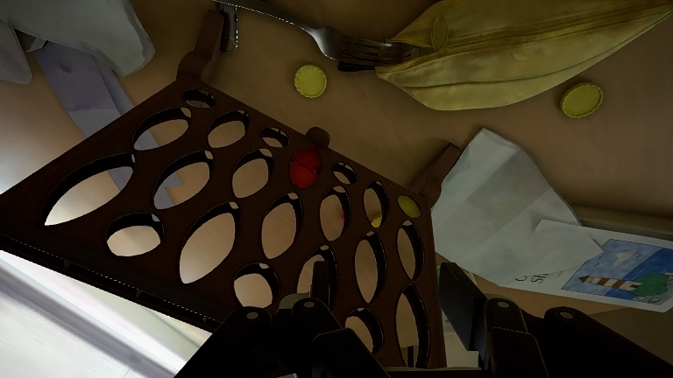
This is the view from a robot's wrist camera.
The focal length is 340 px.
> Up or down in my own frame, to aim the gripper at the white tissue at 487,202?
down
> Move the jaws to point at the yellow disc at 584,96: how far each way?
20.5 centimetres right, 9.6 centimetres up
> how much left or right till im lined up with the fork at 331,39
2.2 centimetres left
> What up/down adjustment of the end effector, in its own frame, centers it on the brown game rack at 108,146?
5.9 centimetres up
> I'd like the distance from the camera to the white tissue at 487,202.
38.0 centimetres
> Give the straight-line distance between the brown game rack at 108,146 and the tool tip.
18.3 centimetres
